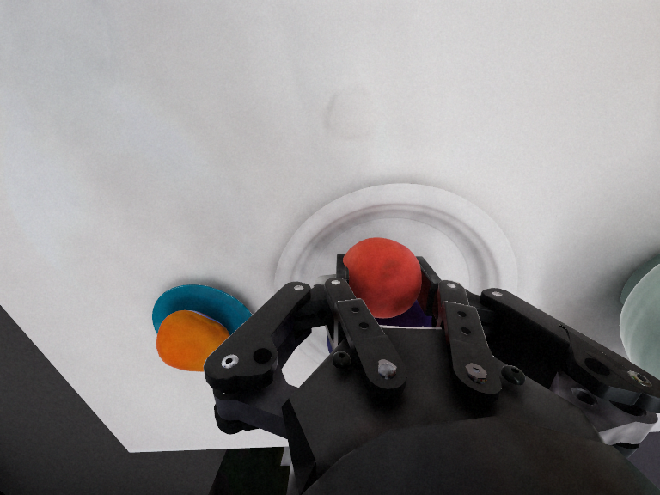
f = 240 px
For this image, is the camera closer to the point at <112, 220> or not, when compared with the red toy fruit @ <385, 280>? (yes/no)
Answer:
no
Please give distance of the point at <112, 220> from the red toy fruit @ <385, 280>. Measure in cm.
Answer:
Approximately 22.0 cm.
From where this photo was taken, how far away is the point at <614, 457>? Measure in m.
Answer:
0.035 m from the camera.
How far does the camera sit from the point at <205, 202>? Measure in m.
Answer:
It's 0.184 m away.
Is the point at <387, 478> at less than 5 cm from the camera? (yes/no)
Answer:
yes
